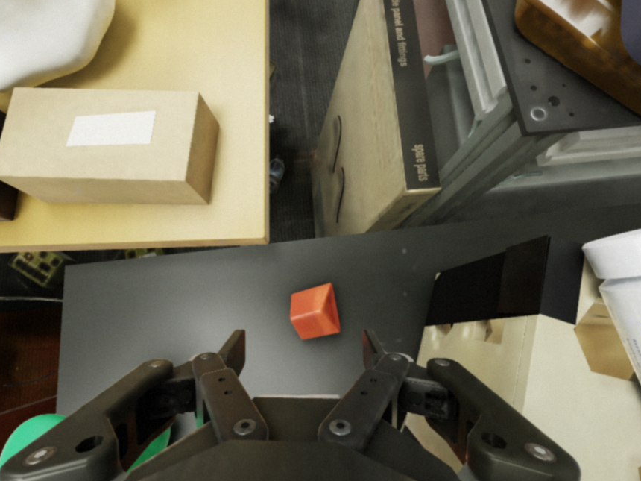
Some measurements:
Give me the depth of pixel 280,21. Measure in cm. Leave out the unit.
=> 129.1
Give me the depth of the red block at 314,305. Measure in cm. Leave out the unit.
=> 24.1
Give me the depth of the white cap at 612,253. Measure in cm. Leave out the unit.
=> 12.3
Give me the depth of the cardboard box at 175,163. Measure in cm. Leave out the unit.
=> 23.7
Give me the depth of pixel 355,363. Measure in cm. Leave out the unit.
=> 26.0
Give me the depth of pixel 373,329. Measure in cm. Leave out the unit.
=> 26.9
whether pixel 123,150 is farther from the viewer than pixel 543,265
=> Yes.
